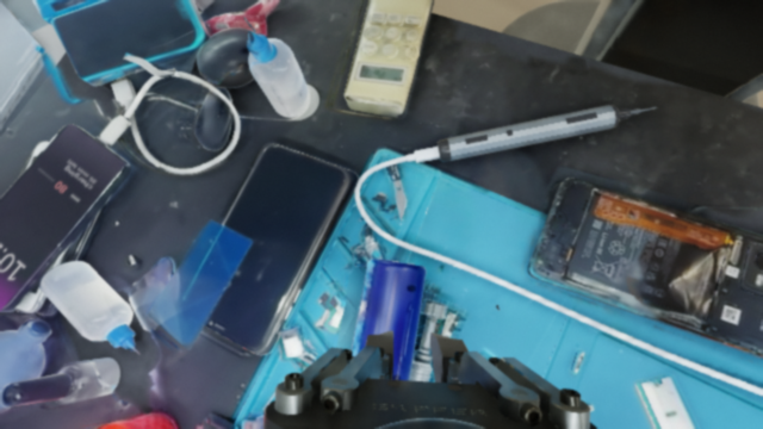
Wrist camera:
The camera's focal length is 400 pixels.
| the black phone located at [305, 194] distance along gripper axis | 3.0 inches. |
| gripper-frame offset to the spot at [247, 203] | Left by 4.9 inches, up by 3.1 inches and forward by 3.1 inches. |
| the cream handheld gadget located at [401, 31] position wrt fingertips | Left by 0.2 inches, up by 8.6 inches and forward by 3.5 inches. |
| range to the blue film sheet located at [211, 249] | 11.9 inches. |
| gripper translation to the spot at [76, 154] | Left by 10.6 inches, up by 4.7 inches and forward by 3.4 inches. |
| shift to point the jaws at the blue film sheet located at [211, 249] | Left by 5.9 inches and up by 1.7 inches. |
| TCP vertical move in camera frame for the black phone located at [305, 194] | Up. |
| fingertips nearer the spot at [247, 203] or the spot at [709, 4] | The spot at [247, 203]. |
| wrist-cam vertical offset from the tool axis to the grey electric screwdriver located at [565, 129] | Up by 5.2 inches. |
